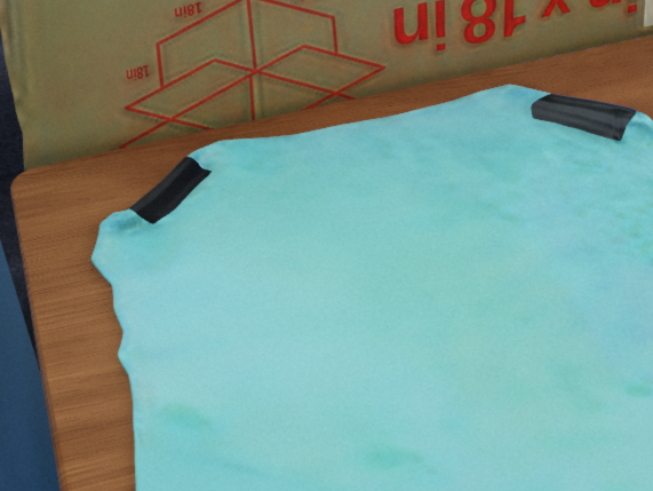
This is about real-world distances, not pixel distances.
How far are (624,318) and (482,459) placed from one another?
0.331 ft

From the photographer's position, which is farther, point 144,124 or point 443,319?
point 144,124

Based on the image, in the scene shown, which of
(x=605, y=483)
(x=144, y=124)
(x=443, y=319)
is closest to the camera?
(x=605, y=483)

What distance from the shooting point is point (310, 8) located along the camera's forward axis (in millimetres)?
631

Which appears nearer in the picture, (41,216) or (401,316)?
(401,316)

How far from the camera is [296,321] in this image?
52.6 centimetres

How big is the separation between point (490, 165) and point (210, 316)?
16.9 centimetres

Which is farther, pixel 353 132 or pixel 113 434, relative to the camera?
pixel 353 132

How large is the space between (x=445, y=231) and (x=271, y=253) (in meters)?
0.083

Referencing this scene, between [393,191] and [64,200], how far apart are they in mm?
167

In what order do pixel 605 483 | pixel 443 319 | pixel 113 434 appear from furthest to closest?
1. pixel 443 319
2. pixel 113 434
3. pixel 605 483

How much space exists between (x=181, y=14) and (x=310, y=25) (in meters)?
0.070

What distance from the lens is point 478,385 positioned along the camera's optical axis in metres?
0.490

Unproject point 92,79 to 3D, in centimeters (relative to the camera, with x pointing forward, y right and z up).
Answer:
(61.7, -12.1, 8.6)

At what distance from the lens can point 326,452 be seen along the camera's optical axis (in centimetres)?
46.8

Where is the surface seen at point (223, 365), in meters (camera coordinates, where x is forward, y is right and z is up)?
(0.507, -0.044, -0.051)

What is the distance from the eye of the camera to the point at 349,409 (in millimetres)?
484

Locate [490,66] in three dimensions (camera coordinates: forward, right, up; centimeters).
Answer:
(67.9, 9.3, 10.1)

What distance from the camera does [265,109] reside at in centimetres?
65.4

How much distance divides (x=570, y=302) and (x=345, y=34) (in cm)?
20.7

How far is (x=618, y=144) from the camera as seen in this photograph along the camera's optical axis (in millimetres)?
612

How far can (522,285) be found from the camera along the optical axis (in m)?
0.535

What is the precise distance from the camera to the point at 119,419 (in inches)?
19.29
